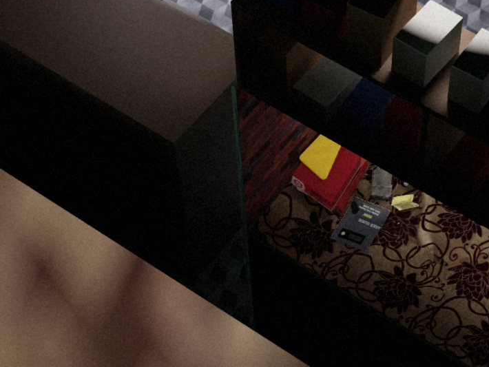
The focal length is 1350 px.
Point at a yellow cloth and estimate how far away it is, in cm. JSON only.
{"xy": [318, 158], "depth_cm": 442.8}
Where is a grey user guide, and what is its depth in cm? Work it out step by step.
Pixel: (356, 227)
Endpoints: (344, 215), (376, 233)
Apparent size = √((376 - 344)² + (233 - 215)²) = 37 px
Real size ≈ 12.5 cm
Distance = focal length · real size / apparent size = 1350 · 12.5 / 37 = 456.1 cm
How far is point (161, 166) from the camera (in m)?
4.50
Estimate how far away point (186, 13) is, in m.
4.68
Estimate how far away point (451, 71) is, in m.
3.25
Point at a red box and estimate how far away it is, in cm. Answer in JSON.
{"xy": [344, 162], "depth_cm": 445.2}
